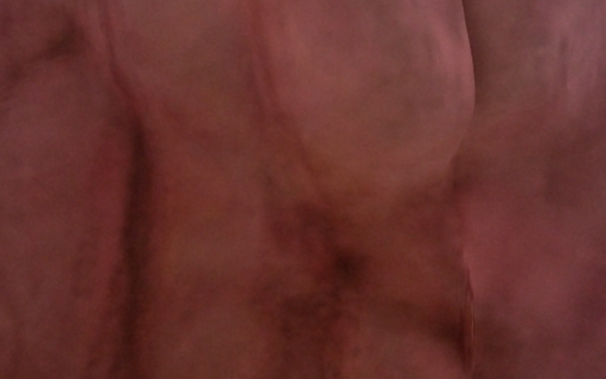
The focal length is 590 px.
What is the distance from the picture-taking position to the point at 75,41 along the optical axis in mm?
93

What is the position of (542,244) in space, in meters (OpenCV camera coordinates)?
(0.034, 0.008, 0.087)

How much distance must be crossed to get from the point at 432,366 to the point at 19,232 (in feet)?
0.208

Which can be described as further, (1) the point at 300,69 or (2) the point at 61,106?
(2) the point at 61,106

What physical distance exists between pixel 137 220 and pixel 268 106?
3.4 cm

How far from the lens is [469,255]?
0.269 feet

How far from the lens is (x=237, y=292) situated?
0.307 ft

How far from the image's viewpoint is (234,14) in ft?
0.235

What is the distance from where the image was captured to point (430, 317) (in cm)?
9.1

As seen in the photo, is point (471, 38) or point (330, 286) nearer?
point (471, 38)

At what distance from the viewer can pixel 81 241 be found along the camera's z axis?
0.293 ft

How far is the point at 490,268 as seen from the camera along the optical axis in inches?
3.16

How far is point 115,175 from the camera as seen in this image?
9.4cm

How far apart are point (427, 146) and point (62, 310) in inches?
2.33

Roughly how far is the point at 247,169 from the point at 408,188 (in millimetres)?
23

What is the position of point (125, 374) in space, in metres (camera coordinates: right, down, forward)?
(-0.029, 0.030, 0.094)

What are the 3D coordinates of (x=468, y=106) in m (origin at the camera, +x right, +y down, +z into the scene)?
(0.019, -0.010, 0.069)

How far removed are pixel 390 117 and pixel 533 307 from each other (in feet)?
0.121

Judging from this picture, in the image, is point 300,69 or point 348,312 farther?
point 348,312

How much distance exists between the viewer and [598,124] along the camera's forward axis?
9.0cm

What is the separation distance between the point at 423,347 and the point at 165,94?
5.3cm
